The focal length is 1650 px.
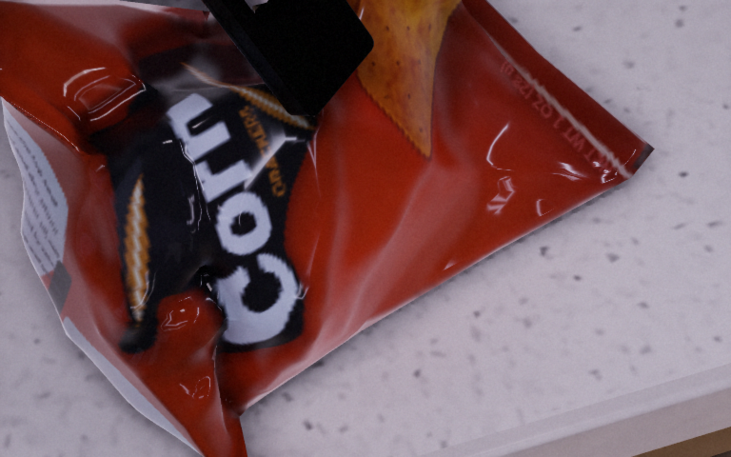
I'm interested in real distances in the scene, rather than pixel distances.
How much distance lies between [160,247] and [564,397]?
0.103 meters

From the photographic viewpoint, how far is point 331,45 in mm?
312

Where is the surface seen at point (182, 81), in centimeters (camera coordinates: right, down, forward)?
(-3.7, -3.0, 33.7)

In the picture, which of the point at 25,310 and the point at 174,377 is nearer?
the point at 174,377

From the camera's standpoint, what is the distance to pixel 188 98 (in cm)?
32.1

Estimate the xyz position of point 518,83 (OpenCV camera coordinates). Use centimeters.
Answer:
(3.5, -3.4, 38.2)

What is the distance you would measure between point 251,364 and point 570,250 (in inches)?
3.34

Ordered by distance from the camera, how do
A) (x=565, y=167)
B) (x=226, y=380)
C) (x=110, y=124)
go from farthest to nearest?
(x=565, y=167), (x=226, y=380), (x=110, y=124)

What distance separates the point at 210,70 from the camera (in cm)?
34.5

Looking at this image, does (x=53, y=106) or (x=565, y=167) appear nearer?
(x=53, y=106)

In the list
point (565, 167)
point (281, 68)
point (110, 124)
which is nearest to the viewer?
point (281, 68)

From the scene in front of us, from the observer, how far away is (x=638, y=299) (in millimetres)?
380

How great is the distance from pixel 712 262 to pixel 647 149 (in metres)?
0.030

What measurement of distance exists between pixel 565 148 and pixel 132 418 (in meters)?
0.116

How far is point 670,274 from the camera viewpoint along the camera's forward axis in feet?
1.255

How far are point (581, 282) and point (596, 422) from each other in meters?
0.034

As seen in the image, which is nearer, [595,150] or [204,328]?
[204,328]

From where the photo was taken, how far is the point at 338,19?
1.024 ft

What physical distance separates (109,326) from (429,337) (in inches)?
3.15

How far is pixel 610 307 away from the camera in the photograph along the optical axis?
1.242ft

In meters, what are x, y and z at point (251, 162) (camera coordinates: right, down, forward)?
(-0.022, -0.013, 0.321)

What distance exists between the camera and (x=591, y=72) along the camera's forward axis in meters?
0.405

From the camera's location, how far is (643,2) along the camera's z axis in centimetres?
41.4
